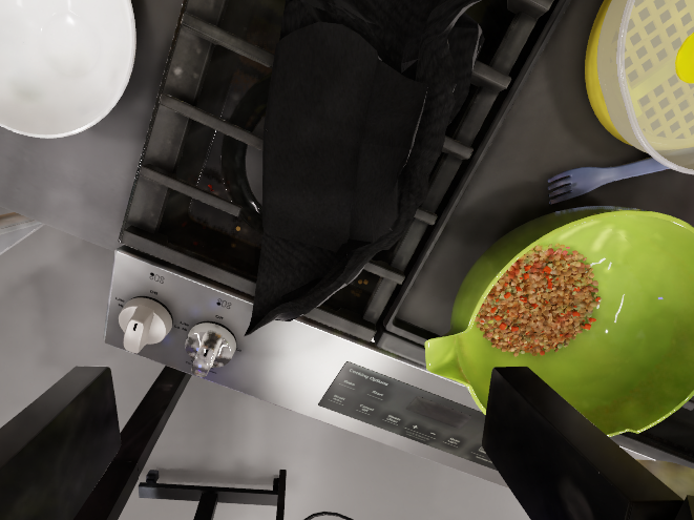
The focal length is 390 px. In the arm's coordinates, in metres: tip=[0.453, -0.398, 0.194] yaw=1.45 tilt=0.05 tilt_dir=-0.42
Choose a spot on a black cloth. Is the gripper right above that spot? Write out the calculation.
Black cloth: at (354, 130)
Spot straight below the gripper: (306, 225)
Offset right in the image ≈ 0.035 m
Offset up in the image ≈ 0.072 m
Image right, in the arm's axes = (cos(yaw), sin(yaw)) = (cos(1.45), sin(1.45)) = (0.121, 0.993)
Image up, in the arm's axes = (-sin(yaw), cos(yaw)) = (-0.993, 0.121)
Move = offset right × image right + offset up × image up = 0.035 × (0.121, 0.993) + 0.072 × (-0.993, 0.121) = (-0.067, 0.043) m
New position = tip + move = (0.453, -0.398) + (-0.067, 0.043) = (0.386, -0.355) m
Length of the move = √((-0.067)² + 0.043²) = 0.080 m
Lined up (within 0.02 m)? 0.080 ≥ 0.02, so no
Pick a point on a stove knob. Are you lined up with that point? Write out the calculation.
Stove knob: at (143, 315)
Spot straight below the gripper: (306, 225)
Offset right in the image ≈ -0.156 m
Offset up in the image ≈ -0.091 m
Image right, in the arm's axes = (cos(yaw), sin(yaw)) = (cos(1.45), sin(1.45)) = (0.121, 0.993)
Image up, in the arm's axes = (-sin(yaw), cos(yaw)) = (-0.993, 0.121)
Move = offset right × image right + offset up × image up = -0.156 × (0.121, 0.993) + (-0.091) × (-0.993, 0.121) = (0.071, -0.166) m
New position = tip + move = (0.453, -0.398) + (0.071, -0.166) = (0.524, -0.564) m
Length of the move = √(0.071² + (-0.166)²) = 0.181 m
Lined up (within 0.02 m)? 0.181 ≥ 0.02, so no
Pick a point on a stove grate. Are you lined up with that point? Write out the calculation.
Stove grate: at (200, 20)
Spot straight below the gripper: (306, 225)
Offset right in the image ≈ -0.080 m
Offset up in the image ≈ 0.150 m
Image right, in the arm's axes = (cos(yaw), sin(yaw)) = (cos(1.45), sin(1.45)) = (0.121, 0.993)
Image up, in the arm's axes = (-sin(yaw), cos(yaw)) = (-0.993, 0.121)
Move = offset right × image right + offset up × image up = -0.080 × (0.121, 0.993) + 0.150 × (-0.993, 0.121) = (-0.159, -0.061) m
New position = tip + move = (0.453, -0.398) + (-0.159, -0.061) = (0.294, -0.459) m
Length of the move = √((-0.159)² + (-0.061)²) = 0.170 m
Lined up (within 0.02 m)? 0.170 ≥ 0.02, so no
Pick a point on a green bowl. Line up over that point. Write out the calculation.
Green bowl: at (648, 339)
Spot straight below the gripper: (306, 225)
Offset right in the image ≈ 0.287 m
Offset up in the image ≈ -0.092 m
Image right, in the arm's axes = (cos(yaw), sin(yaw)) = (cos(1.45), sin(1.45)) = (0.121, 0.993)
Image up, in the arm's axes = (-sin(yaw), cos(yaw)) = (-0.993, 0.121)
Move = offset right × image right + offset up × image up = 0.287 × (0.121, 0.993) + (-0.092) × (-0.993, 0.121) = (0.126, 0.274) m
New position = tip + move = (0.453, -0.398) + (0.126, 0.274) = (0.579, -0.124) m
Length of the move = √(0.126² + 0.274²) = 0.302 m
Lined up to begin with (within 0.02 m)? 0.302 ≥ 0.02, so no
